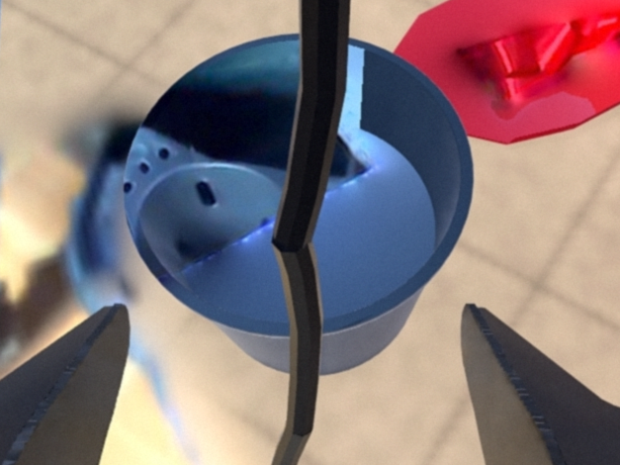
Prompt: I need to know if the black cord @ (301, 183) is closer than 3 in to the camera. (yes/no)
Response: No

Prompt: Depth reading at pixel (309, 70)? [inches] A rough figure will do. Answer in a sentence.
Response: The camera is 4 in from pixel (309, 70).

Prompt: What's the as-the-crow-flies distance from pixel (347, 158) to the black cord @ (301, 183)? [inches] A rough figure will do. Tell me briefly.
Response: Estimated: 27 in.

Prompt: Which object lies further away from the lens, pixel (332, 232) or pixel (296, 151)? Answer in a sentence.
Response: That's pixel (332, 232).

